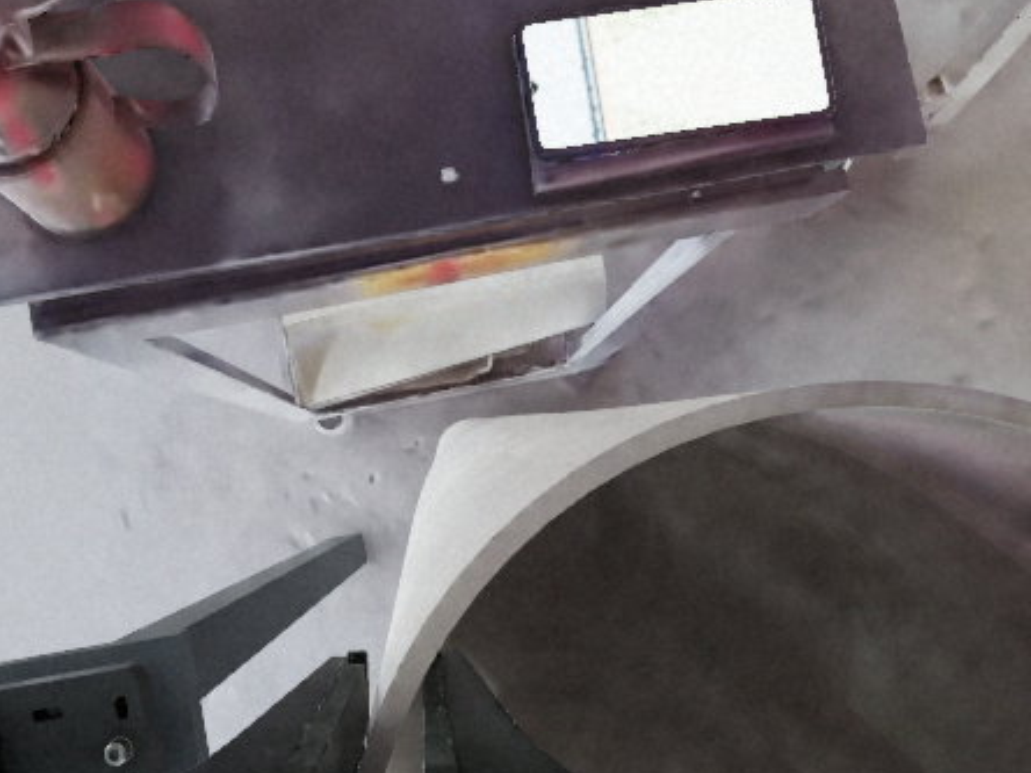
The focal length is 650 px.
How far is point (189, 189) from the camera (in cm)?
35.2
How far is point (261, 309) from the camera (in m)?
0.411
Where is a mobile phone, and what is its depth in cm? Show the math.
Pixel: (753, 103)
Opposite edges: (522, 109), (828, 58)
Span in the image = sqrt((828 - 522)^2 + (109 - 58)^2) = 310 px
Real span: about 16.6 cm
Depth = focal length * real span / span in the image = 650 * 16.6 / 310 = 34.8 cm
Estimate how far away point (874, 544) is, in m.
0.135
